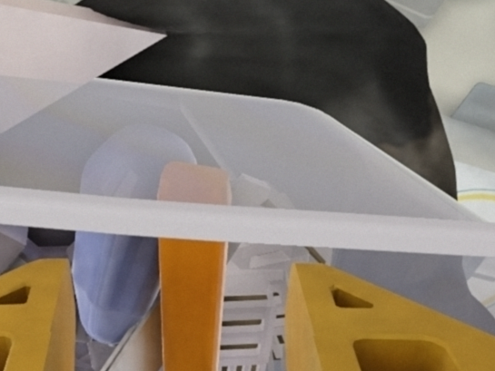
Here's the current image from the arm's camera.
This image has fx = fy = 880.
Compared with the fingertips, the spot at (128, 36) sits off to the side by 0.7 centimeters to the left.
The camera's distance to the spot at (128, 36) comes out to 12.6 centimeters.
